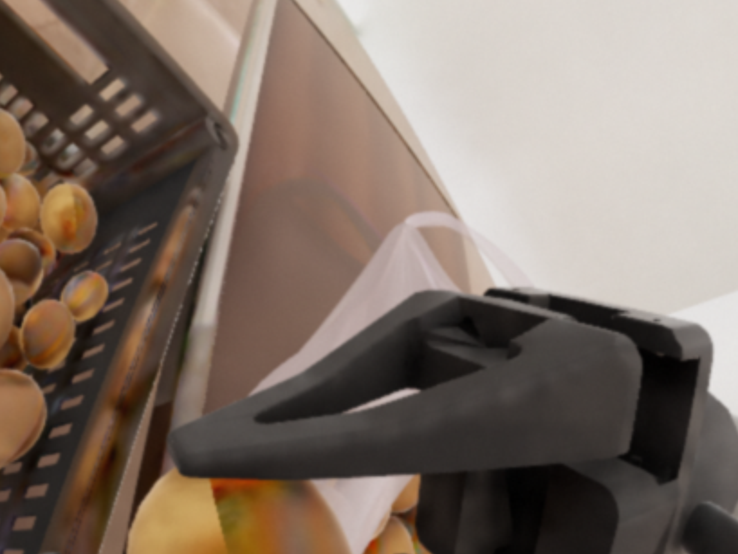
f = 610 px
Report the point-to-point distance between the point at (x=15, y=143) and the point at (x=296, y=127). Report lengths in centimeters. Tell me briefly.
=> Estimated: 30.3cm.
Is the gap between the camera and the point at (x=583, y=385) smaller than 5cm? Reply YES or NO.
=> NO.
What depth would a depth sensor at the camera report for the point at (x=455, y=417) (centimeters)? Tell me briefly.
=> Close to 9.4cm.
